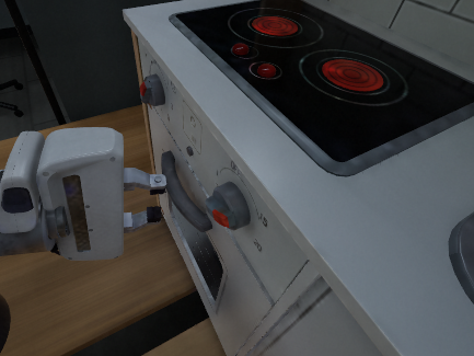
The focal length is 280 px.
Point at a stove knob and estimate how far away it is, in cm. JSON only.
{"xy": [222, 208], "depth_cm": 22.7}
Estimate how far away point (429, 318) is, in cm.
12.3
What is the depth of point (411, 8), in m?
0.314
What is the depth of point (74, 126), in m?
0.897
